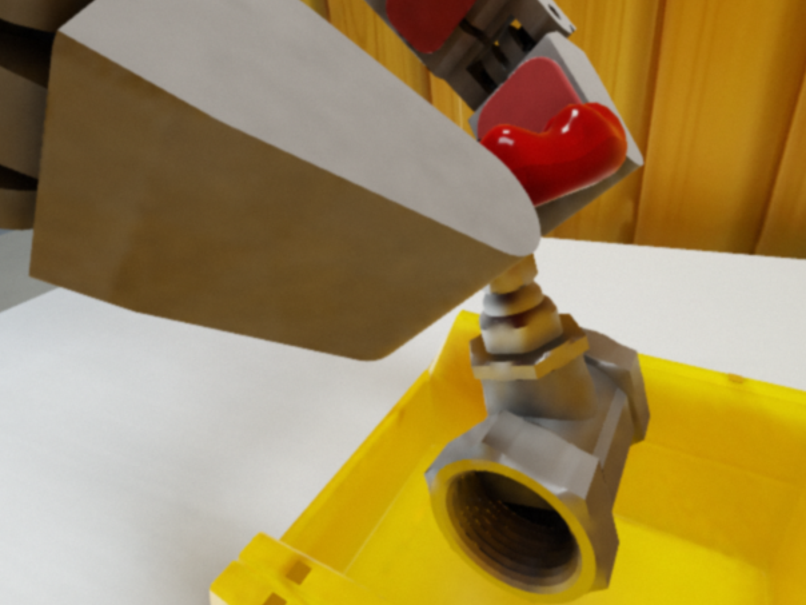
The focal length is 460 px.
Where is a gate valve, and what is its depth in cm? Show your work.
Position in the image: (555, 429)
Endpoints: (498, 587), (579, 327)
Apparent size = √((579 − 498)² + (587 − 327)²) = 272 px
Physical size ≈ 6.2 cm
Depth = focal length × physical size / apparent size = 460 × 6.2 / 272 = 10.5 cm
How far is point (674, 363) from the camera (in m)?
0.159
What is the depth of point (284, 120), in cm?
4.1
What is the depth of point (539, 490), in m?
0.087
